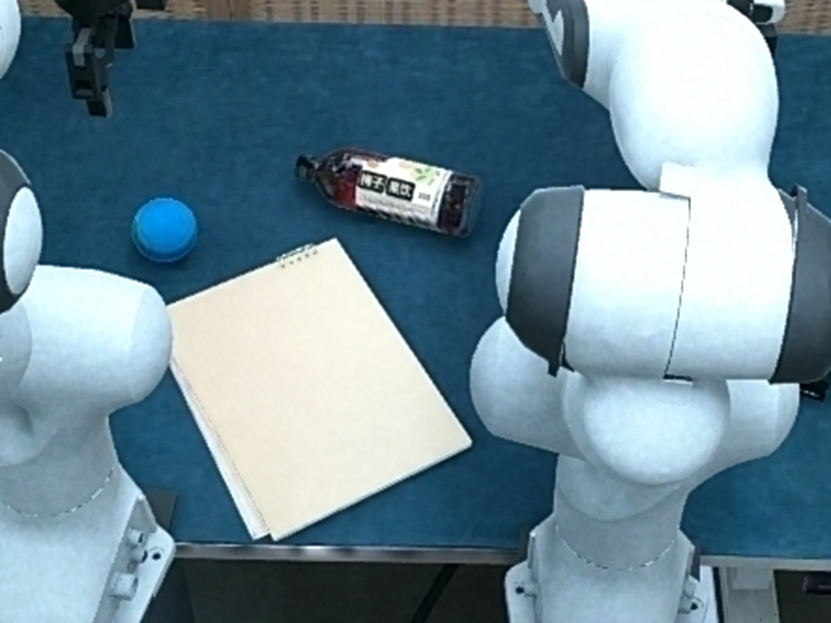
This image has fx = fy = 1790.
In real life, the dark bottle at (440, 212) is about 19 cm long.
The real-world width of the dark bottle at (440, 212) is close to 7 cm.
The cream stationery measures 22 cm across.
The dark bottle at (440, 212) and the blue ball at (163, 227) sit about 29 cm from each other.
